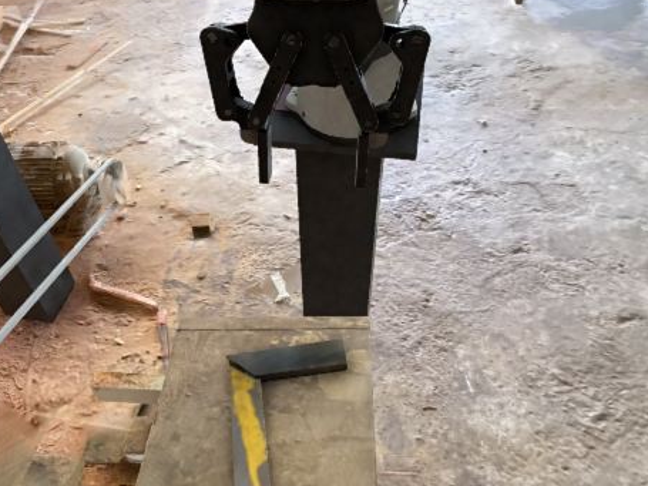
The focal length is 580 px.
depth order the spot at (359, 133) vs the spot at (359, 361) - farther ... the spot at (359, 361)
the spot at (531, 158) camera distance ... 1.8 meters
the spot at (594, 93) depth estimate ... 2.1 meters
